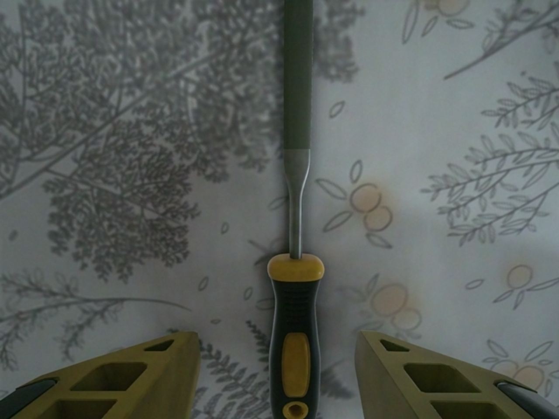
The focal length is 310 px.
**Question:** Determine whether pixel (89,0) or pixel (350,412) is closer to the camera. Format: JSON
**Answer:** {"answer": "pixel (89,0)"}

**Question:** Checking: how far is pixel (127,363) from my camera right now in inches? Format: JSON
**Answer:** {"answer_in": 2.7}

**Question:** What is the distance between the camera and pixel (179,96) in inches? Format: JSON
**Answer:** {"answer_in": 3.6}

